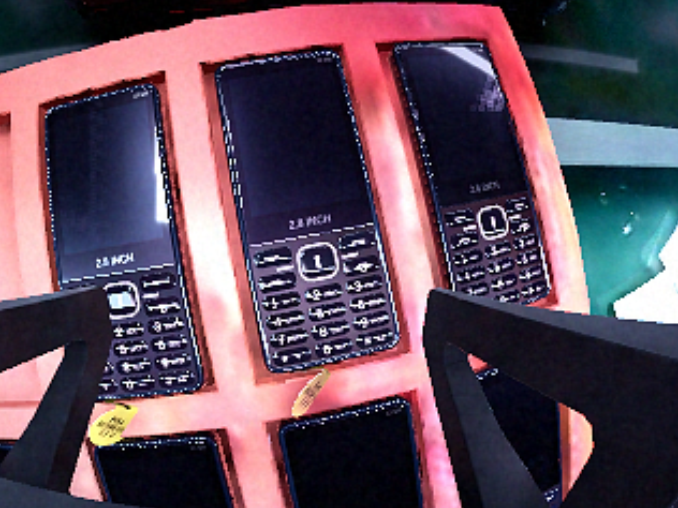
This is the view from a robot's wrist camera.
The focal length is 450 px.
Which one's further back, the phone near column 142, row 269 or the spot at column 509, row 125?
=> spot at column 509, row 125
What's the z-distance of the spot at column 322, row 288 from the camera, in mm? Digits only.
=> 172
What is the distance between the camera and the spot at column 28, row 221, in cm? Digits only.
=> 15.6
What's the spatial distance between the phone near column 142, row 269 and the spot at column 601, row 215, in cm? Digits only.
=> 34.5
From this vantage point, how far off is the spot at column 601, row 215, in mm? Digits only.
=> 336
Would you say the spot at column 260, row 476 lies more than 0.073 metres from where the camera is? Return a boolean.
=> True
